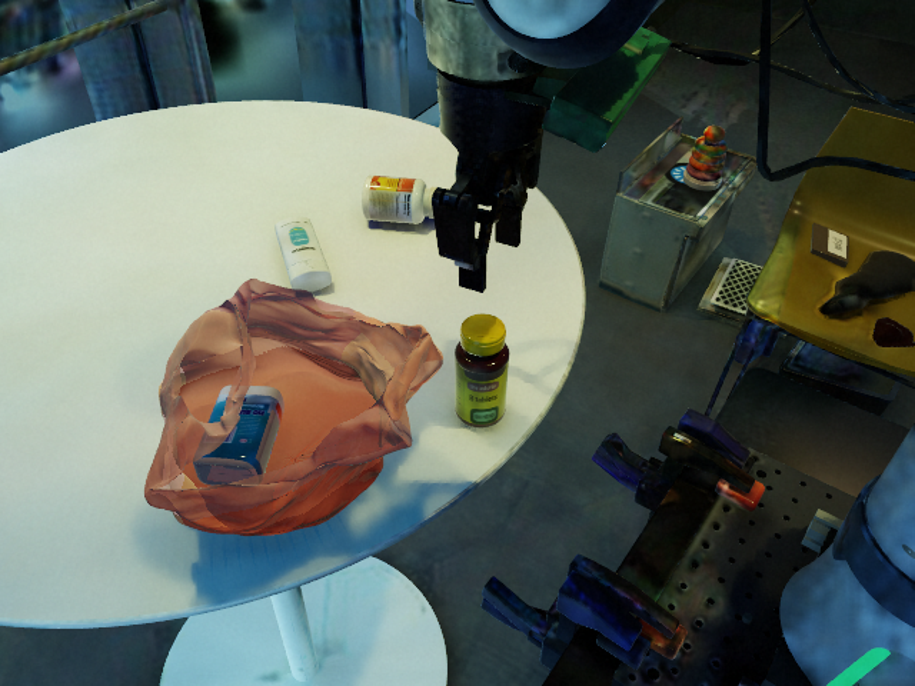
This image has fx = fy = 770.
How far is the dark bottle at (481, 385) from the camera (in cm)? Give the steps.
Actual size ~ 4.8 cm
Edges: (454, 384), (507, 386)
Apparent size = sqrt((507 - 454)**2 + (386 - 384)**2) = 53 px
Distance = focal length * actual size / apparent size = 770 * 4.8 / 53 = 69.7 cm
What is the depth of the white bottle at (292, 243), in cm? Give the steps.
Actual size ~ 4.4 cm
Edges: (280, 247), (315, 236)
Apparent size = sqrt((315 - 280)**2 + (247 - 236)**2) = 37 px
Distance = focal length * actual size / apparent size = 770 * 4.4 / 37 = 91.6 cm
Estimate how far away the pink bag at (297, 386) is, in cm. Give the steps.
Actual size ~ 20.2 cm
Edges: (252, 535), (323, 301)
Apparent size = sqrt((323 - 252)**2 + (535 - 301)**2) = 245 px
Distance = focal length * actual size / apparent size = 770 * 20.2 / 245 = 63.5 cm
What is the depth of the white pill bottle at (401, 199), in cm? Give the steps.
Actual size ~ 8.3 cm
Edges: (362, 196), (428, 202)
Apparent size = sqrt((428 - 362)**2 + (202 - 196)**2) = 66 px
Distance = focal length * actual size / apparent size = 770 * 8.3 / 66 = 96.8 cm
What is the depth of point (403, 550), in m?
1.849
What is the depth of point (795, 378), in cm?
217.1
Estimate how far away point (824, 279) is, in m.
1.491
